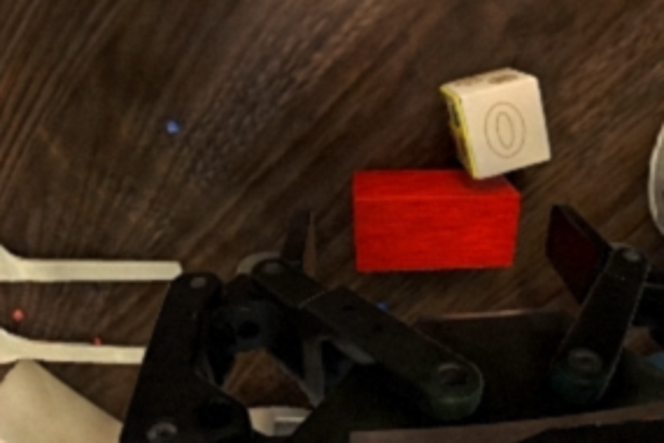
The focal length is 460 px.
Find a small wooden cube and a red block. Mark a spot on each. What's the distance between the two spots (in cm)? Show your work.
Small wooden cube: pixel (509, 99), depth: about 14.2 cm
Red block: pixel (443, 211), depth: about 16.0 cm
Gap in the image plane: about 4.1 cm
Depth gap = 16.0 - 14.2 = 1.8 cm
Distance = sqrt(gap in the image plane^2 + depth gap^2) = sqrt(4.1^2 + 1.8^2) = 4.5 cm
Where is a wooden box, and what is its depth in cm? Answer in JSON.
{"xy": [52, 432], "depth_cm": 20.6}
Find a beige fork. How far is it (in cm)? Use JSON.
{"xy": [85, 271], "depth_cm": 19.4}
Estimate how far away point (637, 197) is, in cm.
19.1
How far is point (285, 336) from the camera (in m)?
0.12
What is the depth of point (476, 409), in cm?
7.5
